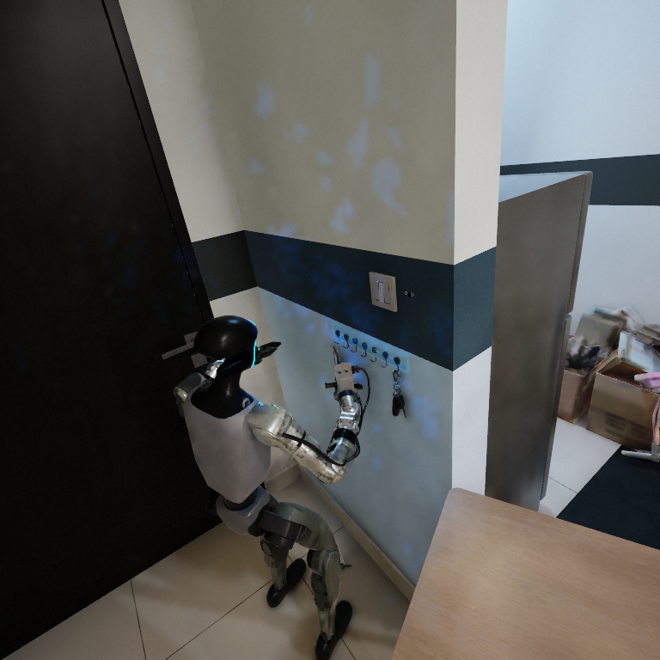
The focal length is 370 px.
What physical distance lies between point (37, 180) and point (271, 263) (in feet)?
2.45

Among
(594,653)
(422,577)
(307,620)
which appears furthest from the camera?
(307,620)

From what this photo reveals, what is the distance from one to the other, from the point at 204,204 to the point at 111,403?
32.81 inches

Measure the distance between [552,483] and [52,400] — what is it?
2157 mm

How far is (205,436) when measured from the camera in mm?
886

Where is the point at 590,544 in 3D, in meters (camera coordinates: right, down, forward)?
(0.547, 0.450, 0.780)

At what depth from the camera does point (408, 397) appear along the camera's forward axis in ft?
3.24

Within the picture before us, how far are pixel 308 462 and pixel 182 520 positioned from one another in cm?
121.9

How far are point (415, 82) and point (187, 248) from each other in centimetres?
103.1

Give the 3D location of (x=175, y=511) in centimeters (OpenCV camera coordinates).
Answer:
(-70.0, 82.5, 168.6)

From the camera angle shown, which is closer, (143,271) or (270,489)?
(143,271)

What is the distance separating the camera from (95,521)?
4.892 ft

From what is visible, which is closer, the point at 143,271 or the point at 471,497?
the point at 471,497

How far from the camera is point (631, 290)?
2141 millimetres

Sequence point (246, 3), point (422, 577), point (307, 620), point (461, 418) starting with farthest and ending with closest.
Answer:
point (307, 620) > point (246, 3) > point (461, 418) > point (422, 577)

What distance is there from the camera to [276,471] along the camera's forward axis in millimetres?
1957

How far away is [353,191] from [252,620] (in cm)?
159.3

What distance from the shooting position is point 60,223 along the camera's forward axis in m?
1.18

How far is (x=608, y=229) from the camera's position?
6.986ft

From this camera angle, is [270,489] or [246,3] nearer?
[246,3]

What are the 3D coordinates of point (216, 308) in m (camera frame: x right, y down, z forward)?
(-0.472, -0.087, 1.539)

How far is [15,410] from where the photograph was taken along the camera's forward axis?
1.24 metres

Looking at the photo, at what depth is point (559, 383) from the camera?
1.41m
